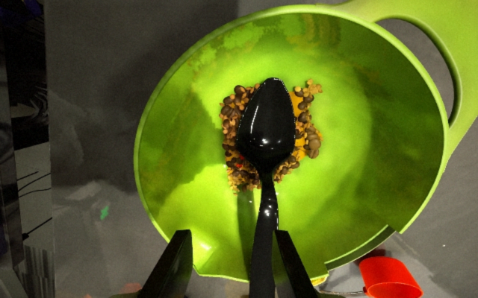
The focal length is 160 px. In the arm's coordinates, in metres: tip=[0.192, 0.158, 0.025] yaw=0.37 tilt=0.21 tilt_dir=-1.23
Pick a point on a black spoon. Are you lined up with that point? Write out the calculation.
Black spoon: at (274, 117)
Going straight down, the gripper lands at: (236, 160)
Error right in the image ~ 0.038 m
Error up in the image ~ 0.048 m
Image right, in the arm's axes = (cos(yaw), sin(yaw)) = (cos(0.37), sin(0.37)) = (0.932, 0.362)
Image up, in the arm's axes = (-sin(yaw), cos(yaw)) = (-0.362, 0.932)
Move = error right * image right + error up * image up = 0.038 * (0.932, 0.362) + 0.048 * (-0.362, 0.932) = (0.018, 0.058) m
Target = tip + move = (0.192, 0.158) + (0.018, 0.058) = (0.210, 0.216) m
Length of the move = sqrt(0.018**2 + 0.058**2) = 0.061 m
Lined up (within 0.02 m)? 0.061 >= 0.02, so no
